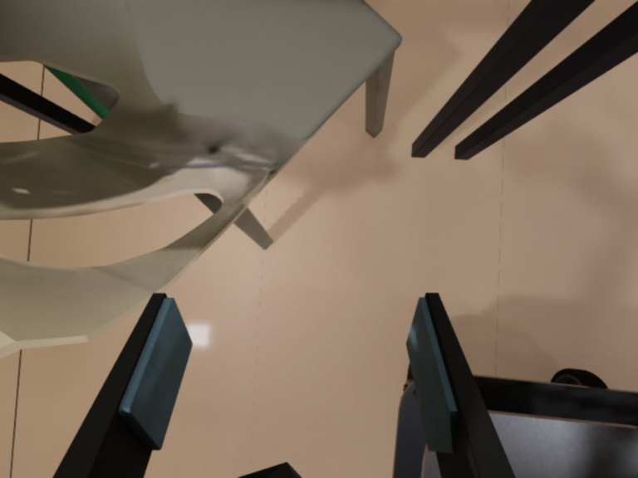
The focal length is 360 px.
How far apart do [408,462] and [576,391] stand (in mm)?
328

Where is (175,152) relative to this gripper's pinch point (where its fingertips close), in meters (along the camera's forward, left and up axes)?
(0.358, 0.187, 0.148)

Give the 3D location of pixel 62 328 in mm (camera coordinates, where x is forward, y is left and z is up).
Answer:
(240, 171, -60)

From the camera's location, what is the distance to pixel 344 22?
509mm

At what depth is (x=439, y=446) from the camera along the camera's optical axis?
10.4cm

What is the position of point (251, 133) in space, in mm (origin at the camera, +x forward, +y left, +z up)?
(496, 93, 146)

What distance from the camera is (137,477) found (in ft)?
0.34

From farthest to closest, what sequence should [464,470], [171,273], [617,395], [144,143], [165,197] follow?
[617,395] > [144,143] > [165,197] > [171,273] > [464,470]

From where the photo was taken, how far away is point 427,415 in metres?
0.11

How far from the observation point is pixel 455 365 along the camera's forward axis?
0.334ft

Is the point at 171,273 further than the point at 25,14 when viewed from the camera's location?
No

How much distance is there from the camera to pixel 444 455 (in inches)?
4.12

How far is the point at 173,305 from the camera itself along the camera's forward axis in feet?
0.40

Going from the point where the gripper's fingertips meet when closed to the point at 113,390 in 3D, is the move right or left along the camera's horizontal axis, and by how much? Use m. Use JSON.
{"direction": "left", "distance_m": 0.047}

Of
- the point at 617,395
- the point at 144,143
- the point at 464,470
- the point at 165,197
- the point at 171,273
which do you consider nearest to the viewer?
the point at 464,470

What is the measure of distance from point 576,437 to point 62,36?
34.32 inches

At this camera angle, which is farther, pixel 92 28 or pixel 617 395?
pixel 617 395

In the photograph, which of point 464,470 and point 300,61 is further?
point 300,61

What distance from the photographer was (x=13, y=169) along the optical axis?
1.196ft

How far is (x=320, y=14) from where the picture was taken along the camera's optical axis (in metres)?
0.51

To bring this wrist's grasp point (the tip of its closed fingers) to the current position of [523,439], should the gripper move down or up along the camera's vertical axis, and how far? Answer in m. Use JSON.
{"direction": "down", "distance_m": 0.243}

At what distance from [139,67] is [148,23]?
65 mm

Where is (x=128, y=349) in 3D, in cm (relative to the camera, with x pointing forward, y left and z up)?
(10.6, 5.6, -3.3)

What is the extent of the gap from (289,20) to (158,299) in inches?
20.15

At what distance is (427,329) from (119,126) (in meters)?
0.51

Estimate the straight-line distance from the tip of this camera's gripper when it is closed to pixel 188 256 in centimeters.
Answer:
27.7
